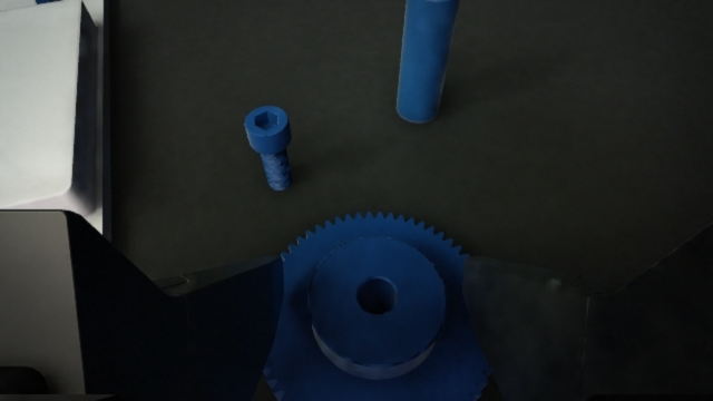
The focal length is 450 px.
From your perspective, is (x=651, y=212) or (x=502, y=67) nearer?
(x=651, y=212)

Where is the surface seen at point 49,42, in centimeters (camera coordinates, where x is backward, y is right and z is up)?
(-16.5, -11.3, 5.8)

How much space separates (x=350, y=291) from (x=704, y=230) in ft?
0.245

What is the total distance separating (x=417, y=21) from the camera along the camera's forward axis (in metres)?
0.136

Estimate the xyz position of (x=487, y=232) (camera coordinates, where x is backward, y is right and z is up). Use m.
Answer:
(-0.140, 0.041, -0.010)

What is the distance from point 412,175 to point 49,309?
124mm

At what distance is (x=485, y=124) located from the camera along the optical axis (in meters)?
0.168

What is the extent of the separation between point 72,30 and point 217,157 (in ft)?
0.253

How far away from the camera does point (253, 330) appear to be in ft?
0.284

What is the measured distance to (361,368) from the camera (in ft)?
0.324

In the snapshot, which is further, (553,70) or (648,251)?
(553,70)

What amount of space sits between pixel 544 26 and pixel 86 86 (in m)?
0.192

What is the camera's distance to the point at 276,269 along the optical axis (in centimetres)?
10.3

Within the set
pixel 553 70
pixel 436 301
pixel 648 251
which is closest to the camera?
pixel 436 301

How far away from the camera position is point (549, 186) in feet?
0.495

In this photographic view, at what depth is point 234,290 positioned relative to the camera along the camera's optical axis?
7.7 cm

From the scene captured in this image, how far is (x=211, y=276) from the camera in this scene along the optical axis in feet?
0.252
